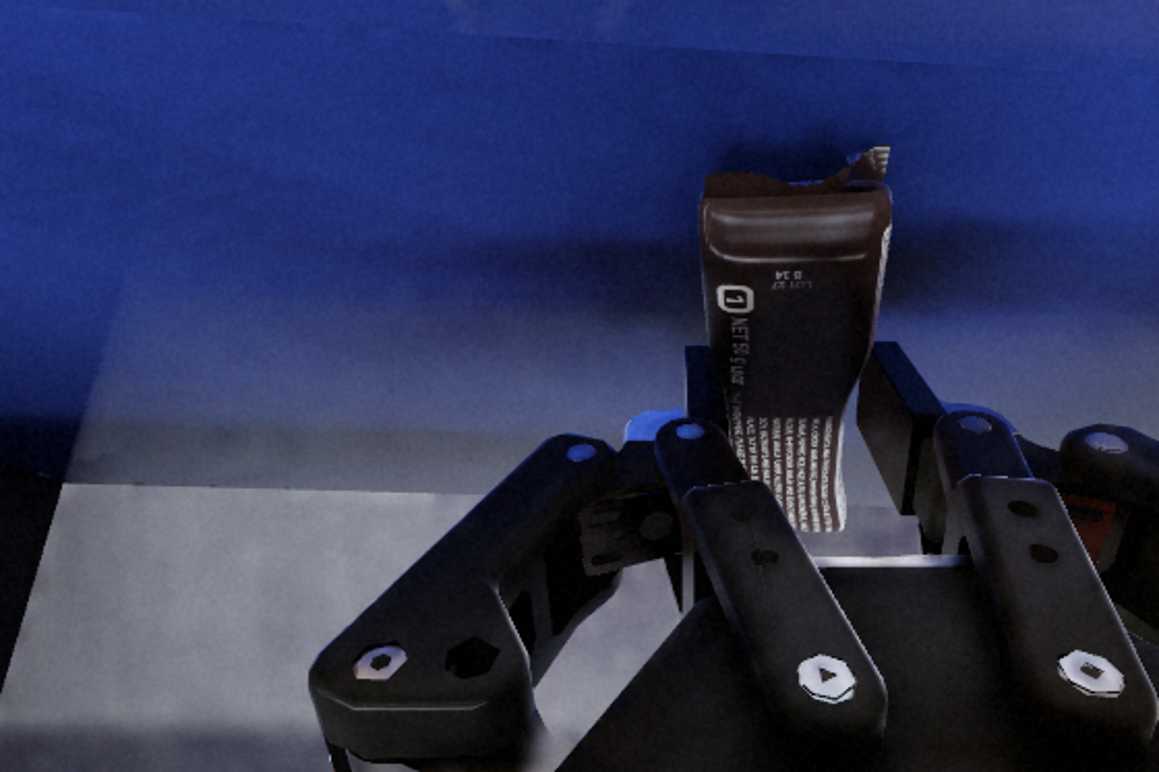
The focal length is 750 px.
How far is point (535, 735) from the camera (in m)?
0.084
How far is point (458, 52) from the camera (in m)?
0.118
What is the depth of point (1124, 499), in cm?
11.6
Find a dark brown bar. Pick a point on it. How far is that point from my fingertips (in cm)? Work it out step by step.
Where the fingertips would meet: at (785, 380), depth ≈ 17.2 cm
Dark brown bar: at (793, 373), depth ≈ 15.4 cm
Forward = object depth - fingertip depth = 15.4 - 17.2 = -1.8 cm
Right of the fingertips ≈ -0.2 cm
Down from the fingertips ≈ -0.2 cm
Distance = √(forward² + right² + down²) = √((-1.8)² + (-0.2)² + (-0.2)²) = 1.8 cm
